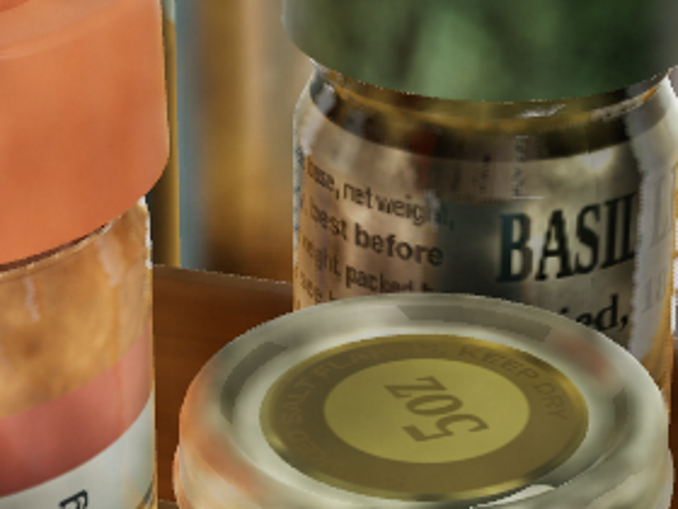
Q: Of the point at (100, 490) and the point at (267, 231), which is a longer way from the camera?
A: point at (267, 231)
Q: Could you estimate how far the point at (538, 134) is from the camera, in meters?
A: 0.304
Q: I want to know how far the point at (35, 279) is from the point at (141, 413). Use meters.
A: 0.025
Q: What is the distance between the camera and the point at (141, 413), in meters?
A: 0.285
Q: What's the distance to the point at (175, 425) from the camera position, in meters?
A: 0.385
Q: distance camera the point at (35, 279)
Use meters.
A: 0.265
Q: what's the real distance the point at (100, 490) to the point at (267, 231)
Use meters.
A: 0.107
